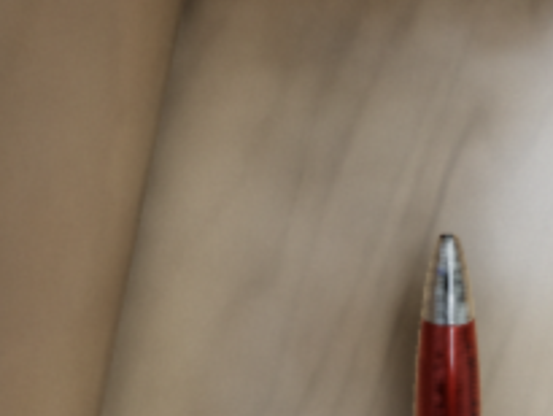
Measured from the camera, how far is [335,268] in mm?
124

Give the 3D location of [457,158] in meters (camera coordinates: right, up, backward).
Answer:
(0.040, 0.011, -0.112)

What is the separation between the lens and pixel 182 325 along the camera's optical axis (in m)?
0.14

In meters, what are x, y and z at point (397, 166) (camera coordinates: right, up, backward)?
(0.028, 0.009, -0.116)

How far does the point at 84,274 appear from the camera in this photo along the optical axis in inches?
4.83

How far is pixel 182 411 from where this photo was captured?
0.14m

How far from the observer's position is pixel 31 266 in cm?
10.7

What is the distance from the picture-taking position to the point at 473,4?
0.347 feet

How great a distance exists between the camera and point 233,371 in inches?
5.34

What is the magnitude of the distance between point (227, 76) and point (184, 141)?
0.02m

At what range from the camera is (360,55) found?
11.5cm

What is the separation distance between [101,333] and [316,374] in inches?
1.91

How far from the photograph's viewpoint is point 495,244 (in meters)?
0.11

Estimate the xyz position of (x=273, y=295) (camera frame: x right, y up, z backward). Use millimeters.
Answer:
(1, -21, -130)

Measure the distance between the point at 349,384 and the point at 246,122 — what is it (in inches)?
2.59
